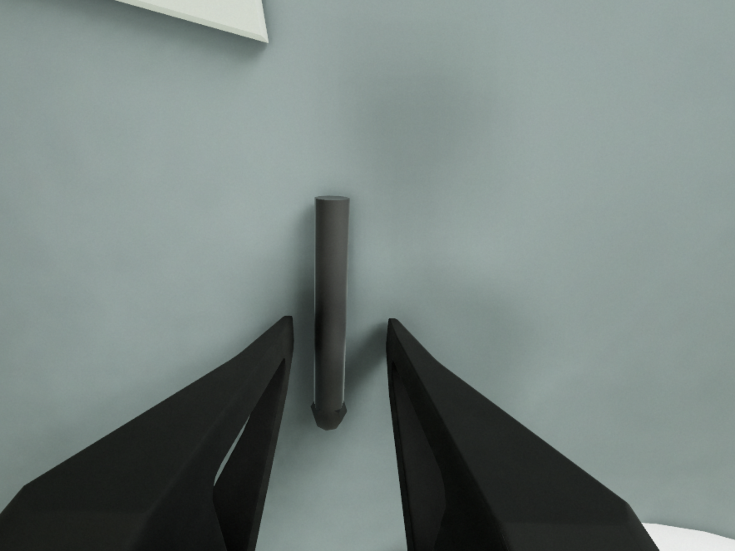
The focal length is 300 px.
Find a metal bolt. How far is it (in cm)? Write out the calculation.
Location: (337, 252)
Endpoints: (314, 312), (346, 313)
Apparent size = √((346 − 314)² + (313 − 312)²) = 32 px
Physical size ≈ 1.1 cm
Depth = focal length × physical size ÷ apparent size = 300 × 1.1 ÷ 32 = 10.3 cm
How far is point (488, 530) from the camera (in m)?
0.038
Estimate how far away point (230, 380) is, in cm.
6.5
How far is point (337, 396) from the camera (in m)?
0.109
